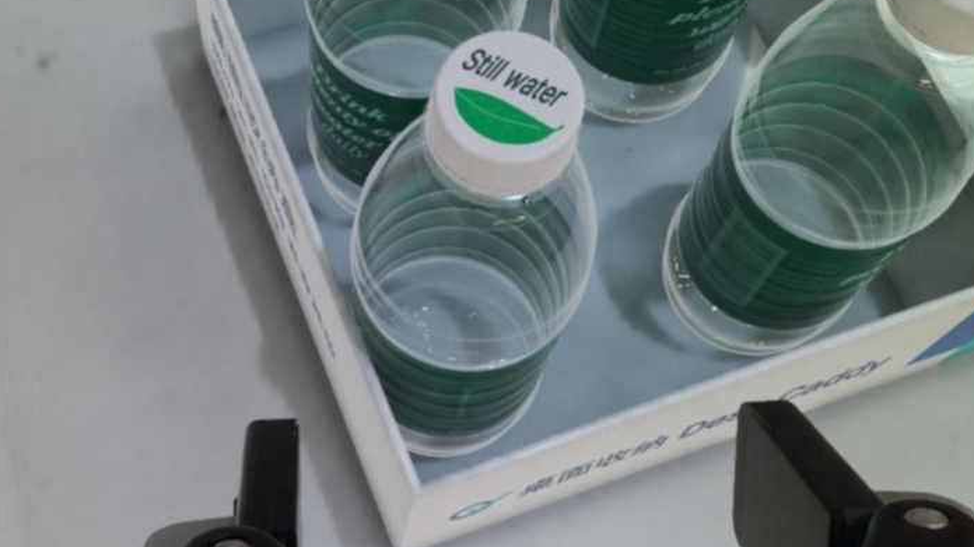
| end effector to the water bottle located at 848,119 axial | 145 mm |
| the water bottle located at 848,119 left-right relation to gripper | Right |
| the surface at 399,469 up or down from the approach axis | Down |
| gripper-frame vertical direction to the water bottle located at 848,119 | Up |
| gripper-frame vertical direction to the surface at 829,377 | Down |
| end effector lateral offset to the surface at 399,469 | 5 mm left |
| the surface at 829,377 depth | 433 mm |
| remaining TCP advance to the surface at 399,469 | 159 mm |
